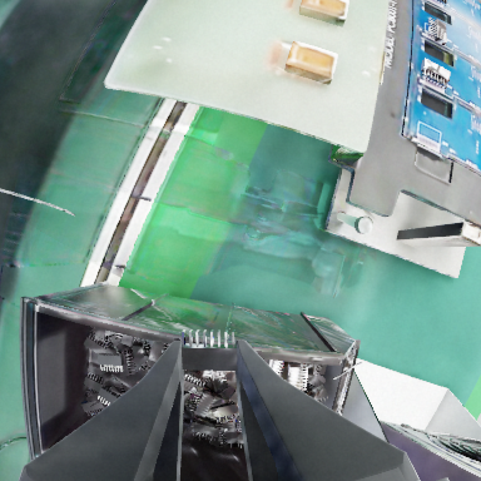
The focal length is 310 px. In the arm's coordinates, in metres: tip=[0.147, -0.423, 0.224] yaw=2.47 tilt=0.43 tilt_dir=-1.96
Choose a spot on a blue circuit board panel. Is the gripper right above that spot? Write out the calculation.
Blue circuit board panel: at (459, 138)
Spot straight below the gripper: (230, 292)
Offset right in the image ≈ 0.156 m
Offset up in the image ≈ 0.105 m
Image right, in the arm's axes = (cos(yaw), sin(yaw)) = (cos(2.47), sin(2.47)) = (-0.783, 0.622)
Image up, in the arm's axes = (-sin(yaw), cos(yaw)) = (-0.622, -0.783)
Move = offset right · image right + offset up · image up = 0.156 · (-0.783, 0.622) + 0.105 · (-0.622, -0.783) = (-0.187, 0.015) m
New position = tip + move = (0.147, -0.423) + (-0.187, 0.015) = (-0.040, -0.408) m
Length of the move = √((-0.187)² + 0.015²) = 0.188 m
Lined up (within 0.02 m)? 0.188 ≥ 0.02, so no
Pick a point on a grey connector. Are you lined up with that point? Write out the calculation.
Grey connector: at (102, 357)
Spot straight below the gripper: (230, 292)
Offset right in the image ≈ -0.099 m
Offset up in the image ≈ -0.046 m
Image right, in the arm's axes = (cos(yaw), sin(yaw)) = (cos(2.47), sin(2.47)) = (-0.783, 0.622)
Image up, in the arm's axes = (-sin(yaw), cos(yaw)) = (-0.622, -0.783)
Move = offset right · image right + offset up · image up = -0.099 · (-0.783, 0.622) + (-0.046) · (-0.622, -0.783) = (0.106, -0.026) m
New position = tip + move = (0.147, -0.423) + (0.106, -0.026) = (0.253, -0.449) m
Length of the move = √(0.106² + (-0.026)²) = 0.109 m
Lined up (within 0.02 m)? 0.109 ≥ 0.02, so no
